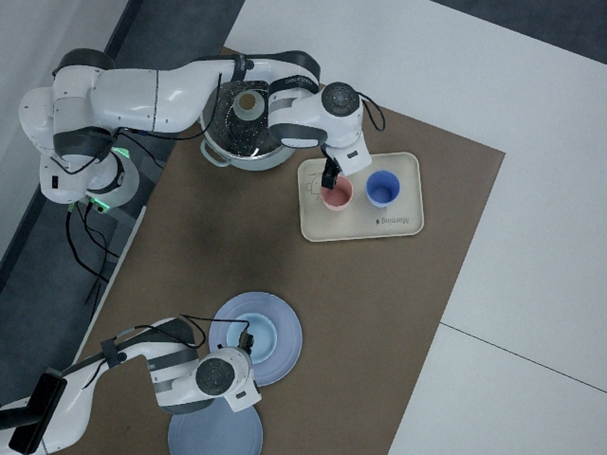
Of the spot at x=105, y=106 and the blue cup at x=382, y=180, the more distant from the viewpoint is the blue cup at x=382, y=180.
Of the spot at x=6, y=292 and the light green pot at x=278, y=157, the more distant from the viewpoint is the spot at x=6, y=292.
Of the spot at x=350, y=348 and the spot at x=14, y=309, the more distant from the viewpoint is the spot at x=14, y=309.
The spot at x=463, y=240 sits six feet from the camera.
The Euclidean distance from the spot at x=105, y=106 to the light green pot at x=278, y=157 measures two feet.
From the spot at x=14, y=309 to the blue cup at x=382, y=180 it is five feet.
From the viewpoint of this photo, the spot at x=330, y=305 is six feet away.
